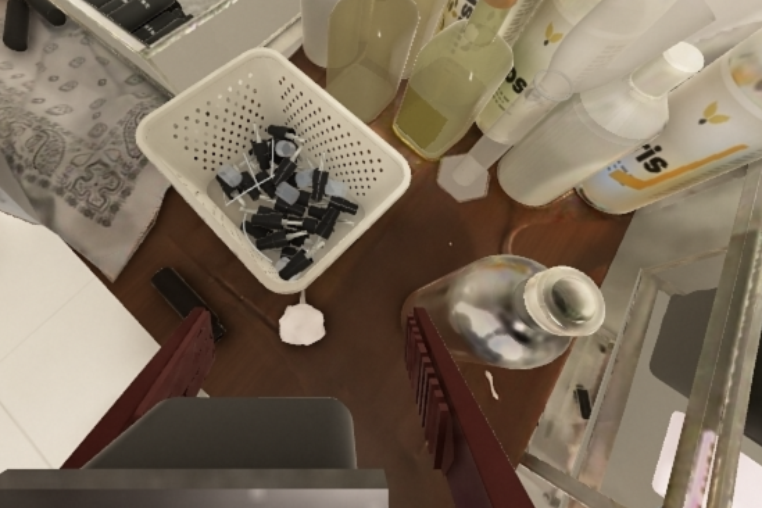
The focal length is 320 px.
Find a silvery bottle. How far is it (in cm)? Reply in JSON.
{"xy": [519, 294], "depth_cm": 17.2}
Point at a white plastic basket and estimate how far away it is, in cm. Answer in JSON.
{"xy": [399, 172], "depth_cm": 27.7}
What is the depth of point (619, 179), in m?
0.336
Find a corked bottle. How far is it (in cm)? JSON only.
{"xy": [368, 52], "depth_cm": 31.3}
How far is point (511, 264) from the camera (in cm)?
18.9
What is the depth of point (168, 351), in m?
0.096
